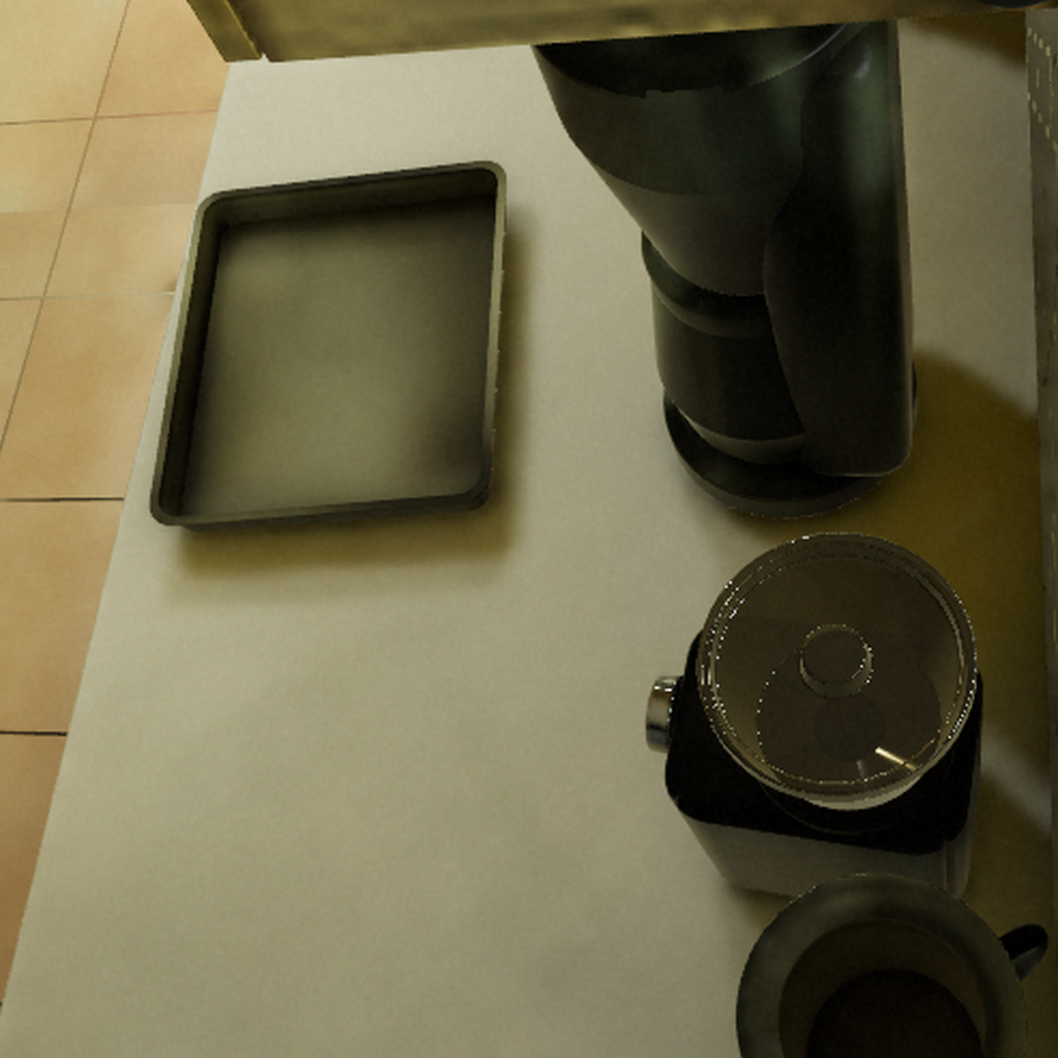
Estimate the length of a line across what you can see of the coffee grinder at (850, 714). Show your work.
Real span: about 16.9 cm
Edges: (646, 712), (982, 716)
Apparent span = sqrt((982 - 646)^2 + (716 - 712)^2) = 336 px
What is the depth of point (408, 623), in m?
1.023
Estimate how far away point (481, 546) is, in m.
1.038
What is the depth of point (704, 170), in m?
0.680
